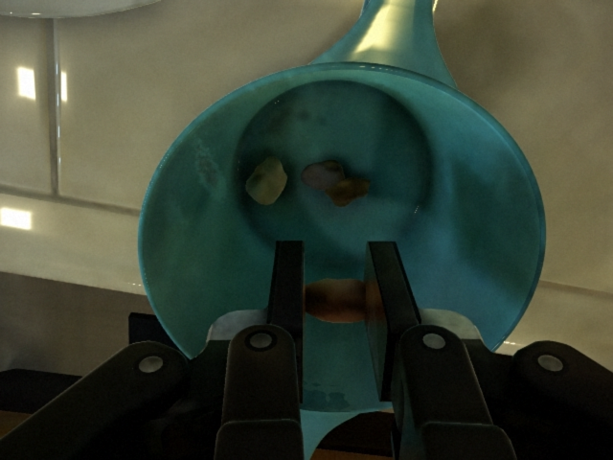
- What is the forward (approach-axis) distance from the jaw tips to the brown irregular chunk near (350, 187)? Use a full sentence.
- Measured along the approach axis, the fingertips are short of the brown irregular chunk near (350, 187) by 4.1 centimetres.
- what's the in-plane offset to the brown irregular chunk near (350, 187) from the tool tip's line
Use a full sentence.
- In the wrist camera view, aligning the jaws with the brown irregular chunk near (350, 187) takes a move of 0.7 centimetres to the right and 0.6 centimetres up.
